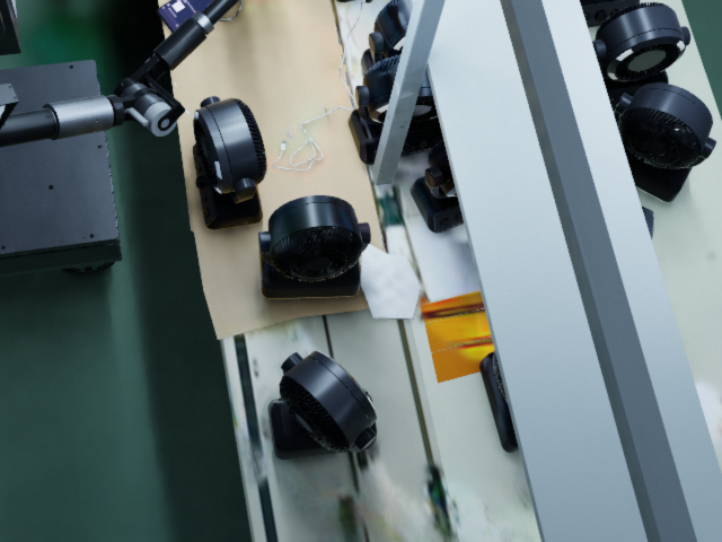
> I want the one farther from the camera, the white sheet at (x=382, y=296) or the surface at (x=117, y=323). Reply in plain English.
I think the surface at (x=117, y=323).
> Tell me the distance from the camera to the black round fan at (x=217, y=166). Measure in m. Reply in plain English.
Its depth is about 2.41 metres.
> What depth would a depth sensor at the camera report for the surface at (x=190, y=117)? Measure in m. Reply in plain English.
Roughly 2.70 metres.
